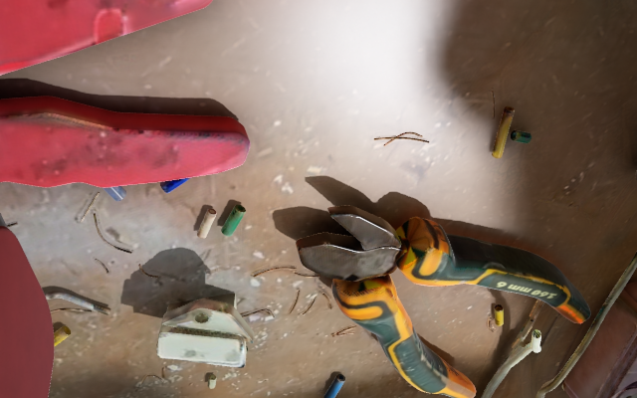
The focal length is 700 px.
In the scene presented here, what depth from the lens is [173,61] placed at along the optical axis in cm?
20.9

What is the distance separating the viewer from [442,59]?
23.8 centimetres

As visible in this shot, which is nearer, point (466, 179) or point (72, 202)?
point (72, 202)

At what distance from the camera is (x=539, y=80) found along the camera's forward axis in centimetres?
25.7

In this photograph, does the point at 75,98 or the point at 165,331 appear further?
the point at 165,331

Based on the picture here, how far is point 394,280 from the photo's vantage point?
308 millimetres

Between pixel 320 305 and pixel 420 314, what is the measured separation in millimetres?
55

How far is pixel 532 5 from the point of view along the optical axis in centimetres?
23.5

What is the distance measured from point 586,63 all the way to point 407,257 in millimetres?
99

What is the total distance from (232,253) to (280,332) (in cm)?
5.8

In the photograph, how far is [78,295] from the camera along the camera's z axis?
0.847ft

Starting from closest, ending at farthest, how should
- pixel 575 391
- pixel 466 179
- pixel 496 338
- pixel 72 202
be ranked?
pixel 72 202 → pixel 466 179 → pixel 496 338 → pixel 575 391

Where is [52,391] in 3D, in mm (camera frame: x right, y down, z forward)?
(-110, 80, 288)

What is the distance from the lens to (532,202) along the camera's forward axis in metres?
0.30

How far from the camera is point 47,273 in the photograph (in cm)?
24.7

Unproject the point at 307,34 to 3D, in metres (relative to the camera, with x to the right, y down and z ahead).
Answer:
(-0.004, -0.051, 0.217)

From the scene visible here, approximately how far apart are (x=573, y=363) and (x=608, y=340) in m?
0.04
